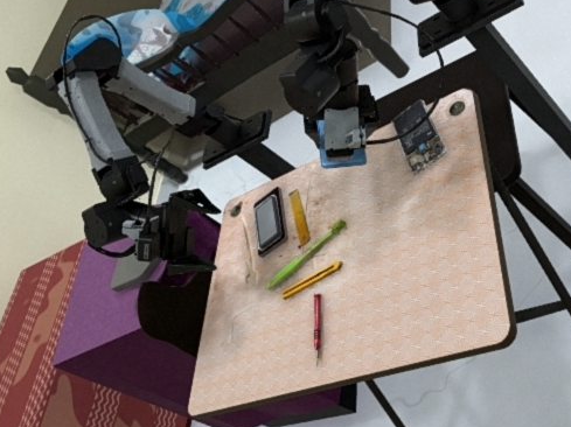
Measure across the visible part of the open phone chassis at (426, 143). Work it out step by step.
Real span ≈ 7.3 cm
Edges: (405, 158), (439, 134)
Span in the image = √((439 - 405)² + (158 - 134)²) = 42 px
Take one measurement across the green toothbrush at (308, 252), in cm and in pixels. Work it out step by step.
Real span ≈ 18.8 cm
Edges: (267, 289), (343, 221)
Span in the image = √((343 - 267)² + (289 - 221)²) = 102 px
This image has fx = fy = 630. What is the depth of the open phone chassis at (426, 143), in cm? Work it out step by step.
Depth = focal length · real span / span in the image = 630 · 7.3 / 42 = 109.5 cm
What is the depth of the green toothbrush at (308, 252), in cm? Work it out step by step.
Depth = focal length · real span / span in the image = 630 · 18.8 / 102 = 116.1 cm
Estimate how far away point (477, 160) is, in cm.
97.8
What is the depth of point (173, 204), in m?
1.062
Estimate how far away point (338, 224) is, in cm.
108.9
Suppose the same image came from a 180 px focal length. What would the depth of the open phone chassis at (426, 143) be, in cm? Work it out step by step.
Depth = focal length · real span / span in the image = 180 · 7.3 / 42 = 31.3 cm
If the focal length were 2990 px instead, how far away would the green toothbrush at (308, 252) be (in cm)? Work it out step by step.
Depth = focal length · real span / span in the image = 2990 · 18.8 / 102 = 551.1 cm
